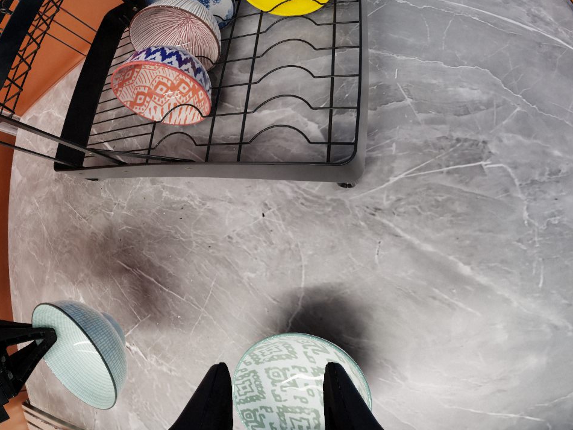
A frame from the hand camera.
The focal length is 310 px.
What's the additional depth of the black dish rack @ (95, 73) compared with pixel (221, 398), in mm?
319 mm.
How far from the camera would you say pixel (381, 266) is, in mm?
269 mm.
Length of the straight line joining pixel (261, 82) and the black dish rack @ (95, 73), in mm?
288 mm.
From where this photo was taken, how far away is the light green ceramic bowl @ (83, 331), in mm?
196 mm.
